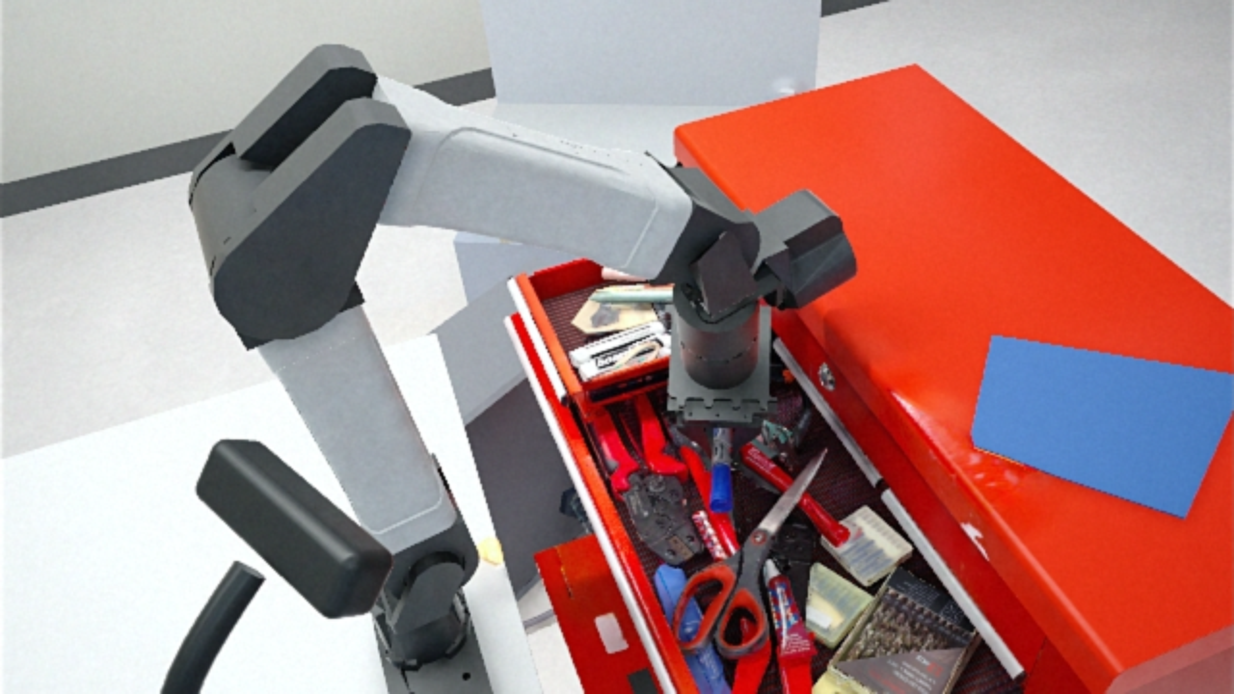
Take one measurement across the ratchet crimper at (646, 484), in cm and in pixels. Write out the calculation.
Physical size ≈ 6.1 cm
Edge pixels: (619, 500), (684, 464)
Size in pixels = sqrt((684 - 619)^2 + (500 - 464)^2) = 74 px
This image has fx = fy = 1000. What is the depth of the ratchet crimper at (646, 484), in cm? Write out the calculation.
Depth = focal length * physical size / size in pixels = 1000 * 6.1 / 74 = 82.4 cm
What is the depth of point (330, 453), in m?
0.571
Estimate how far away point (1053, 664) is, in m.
0.574
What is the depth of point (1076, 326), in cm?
70.3
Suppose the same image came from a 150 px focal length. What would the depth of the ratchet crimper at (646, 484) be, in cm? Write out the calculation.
Depth = focal length * physical size / size in pixels = 150 * 6.1 / 74 = 12.4 cm
